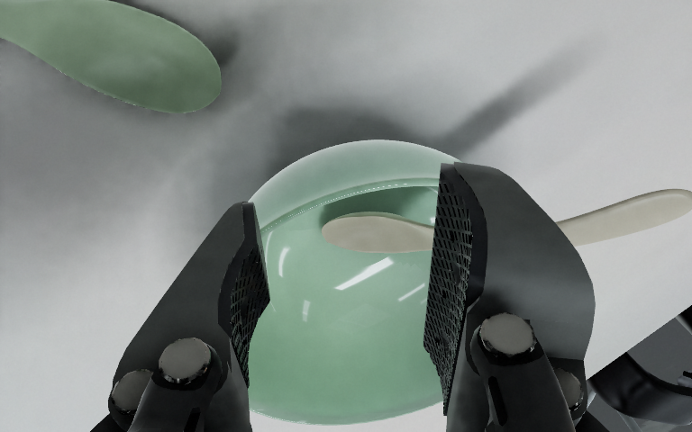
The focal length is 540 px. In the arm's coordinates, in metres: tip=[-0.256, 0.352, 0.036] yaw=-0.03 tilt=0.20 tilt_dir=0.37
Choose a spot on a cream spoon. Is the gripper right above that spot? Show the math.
Cream spoon: at (670, 210)
Going straight down, the gripper lands at: (297, 34)
Gap right in the picture ≈ 0.109 m
Gap up in the picture ≈ -0.036 m
Picture right, in the arm's axes = (cos(yaw), sin(yaw)) = (cos(-0.03), sin(-0.03)) = (1.000, -0.030)
Picture up, in the arm's axes = (-sin(yaw), cos(yaw)) = (0.030, 1.000)
Move = gap right · picture right + gap up · picture up = 0.109 · (1.000, -0.030) + (-0.036) · (0.030, 1.000) = (0.108, -0.039) m
Goal = tip + move = (-0.256, 0.352) + (0.108, -0.039) = (-0.148, 0.313) m
Length of the move = √(0.108² + (-0.039)²) = 0.115 m
Lined up (within 0.02 m)? 0.115 ≥ 0.02, so no
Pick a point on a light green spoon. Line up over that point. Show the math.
Light green spoon: at (79, 32)
Going straight down, the gripper lands at: (297, 34)
Gap right in the picture ≈ -0.076 m
Gap up in the picture ≈ 0.013 m
Picture right, in the arm's axes = (cos(yaw), sin(yaw)) = (cos(-0.03), sin(-0.03)) = (1.000, -0.030)
Picture up, in the arm's axes = (-sin(yaw), cos(yaw)) = (0.030, 1.000)
Move = gap right · picture right + gap up · picture up = -0.076 · (1.000, -0.030) + 0.013 · (0.030, 1.000) = (-0.076, 0.015) m
Goal = tip + move = (-0.256, 0.352) + (-0.076, 0.015) = (-0.332, 0.367) m
Length of the move = √((-0.076)² + 0.015²) = 0.077 m
Lined up before the move (within 0.02 m)? 0.077 ≥ 0.02, so no
